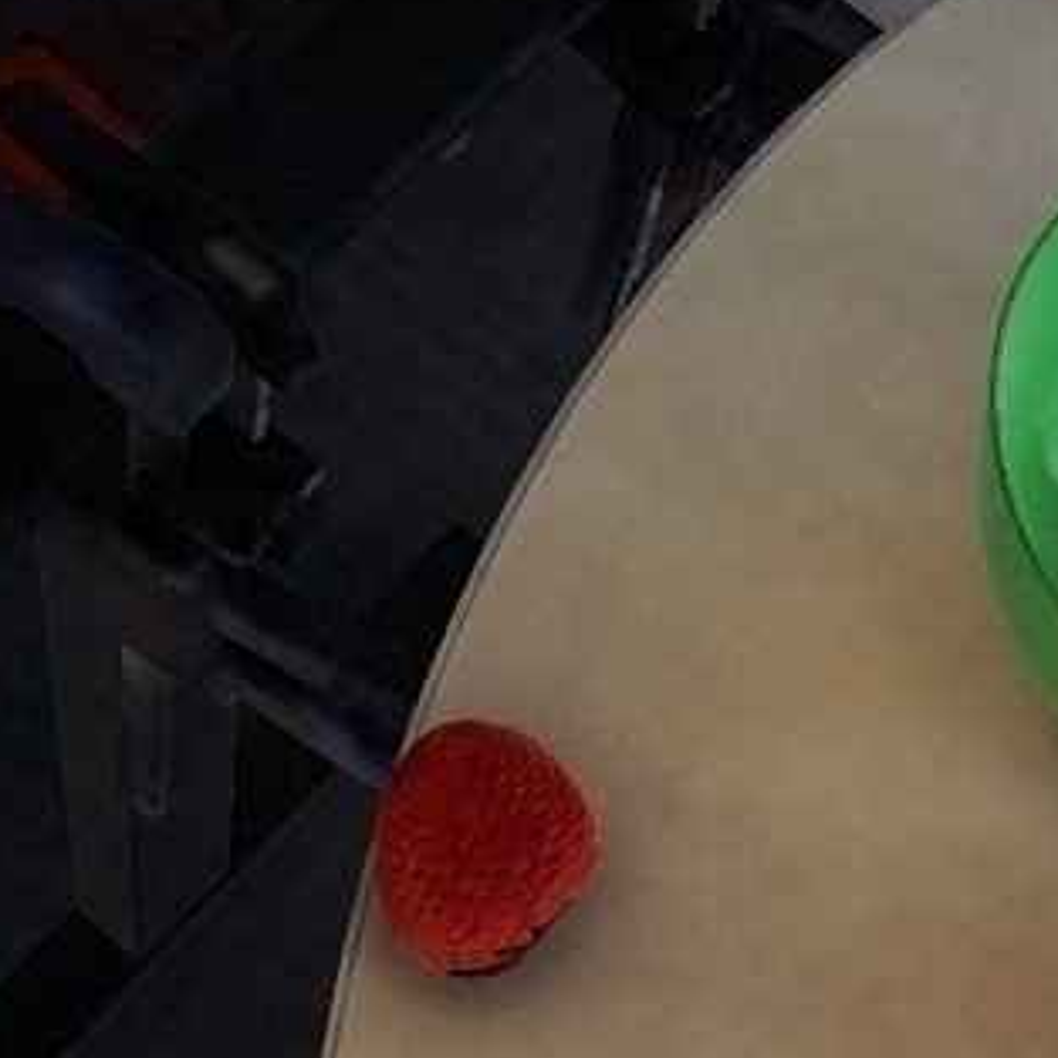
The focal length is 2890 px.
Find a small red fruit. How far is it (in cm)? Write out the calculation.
Pixel: (501, 843)
Edge pixels: (395, 935), (552, 753)
Apparent size = √((552 − 395)² + (935 − 753)²) = 240 px
True size ≈ 4.7 cm
Distance = focal length × true size ÷ apparent size = 2890 × 4.7 ÷ 240 = 56.6 cm
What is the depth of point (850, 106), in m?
0.693
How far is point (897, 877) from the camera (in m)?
0.622
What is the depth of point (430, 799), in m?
0.558
